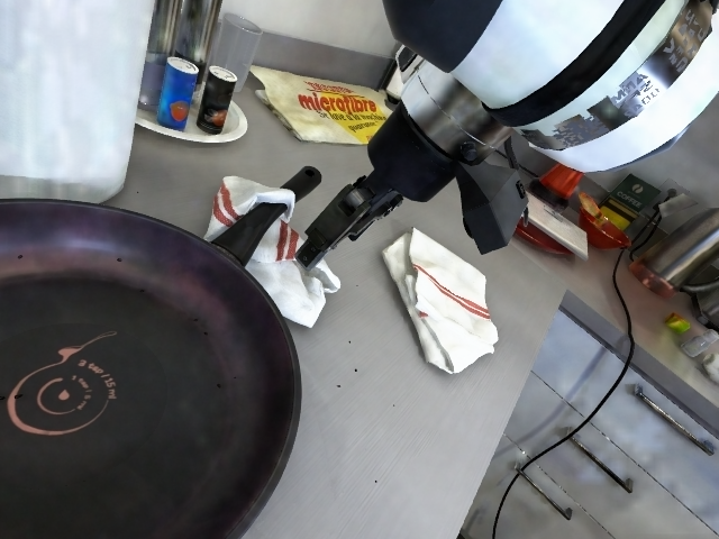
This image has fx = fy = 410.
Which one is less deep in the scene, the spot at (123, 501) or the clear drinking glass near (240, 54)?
spot at (123, 501)
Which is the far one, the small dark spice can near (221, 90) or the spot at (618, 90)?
small dark spice can near (221, 90)
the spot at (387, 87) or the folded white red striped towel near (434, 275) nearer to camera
folded white red striped towel near (434, 275)
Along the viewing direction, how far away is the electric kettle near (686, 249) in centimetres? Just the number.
105.0
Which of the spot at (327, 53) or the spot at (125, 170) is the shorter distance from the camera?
spot at (125, 170)
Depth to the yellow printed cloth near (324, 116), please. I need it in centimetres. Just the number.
89.2
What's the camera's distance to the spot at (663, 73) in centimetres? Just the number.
17.6
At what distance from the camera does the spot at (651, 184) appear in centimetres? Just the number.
120.8
